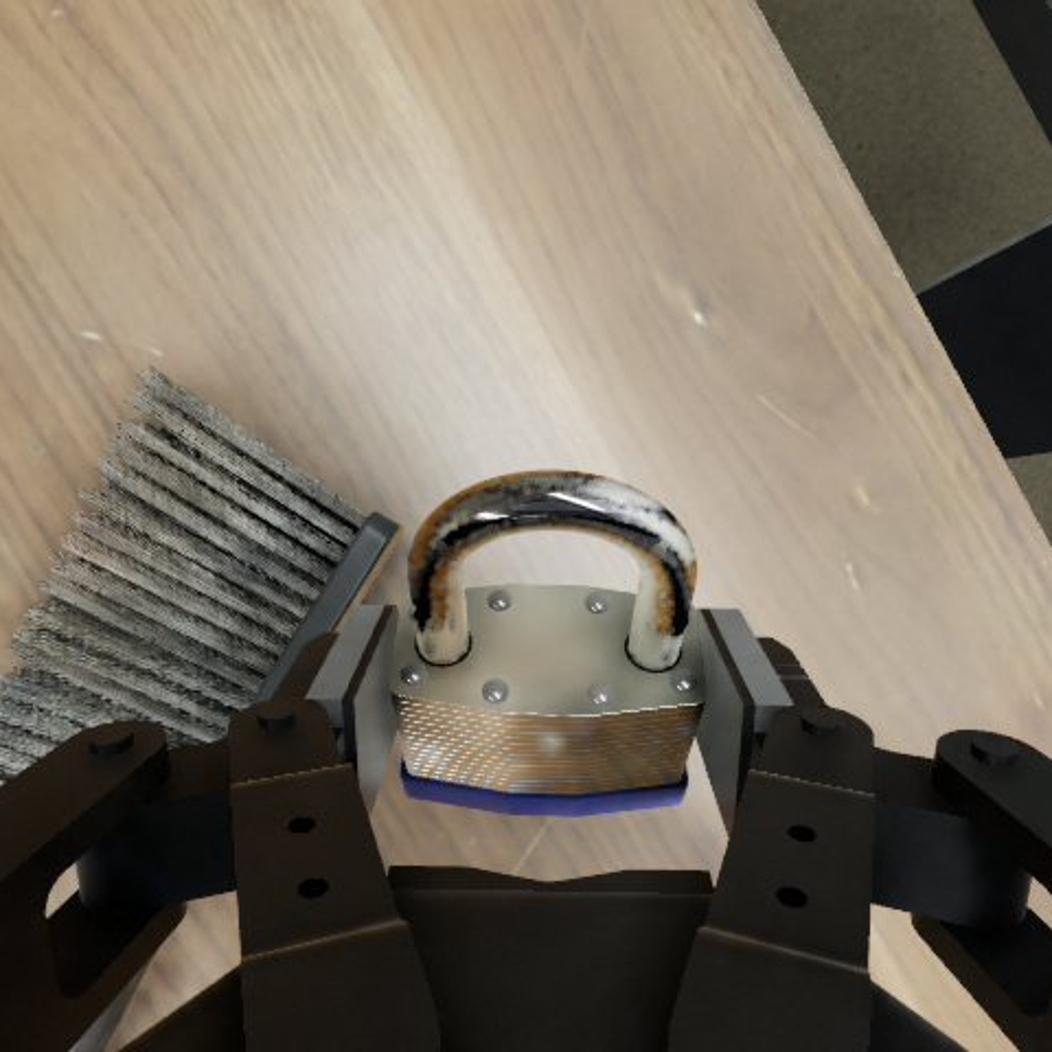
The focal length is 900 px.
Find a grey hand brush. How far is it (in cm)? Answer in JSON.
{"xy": [215, 605], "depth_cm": 24.2}
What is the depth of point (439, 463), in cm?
26.6
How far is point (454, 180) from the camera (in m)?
0.27
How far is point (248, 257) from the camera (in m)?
0.26
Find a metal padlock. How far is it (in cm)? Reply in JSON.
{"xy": [518, 726], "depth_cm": 13.9}
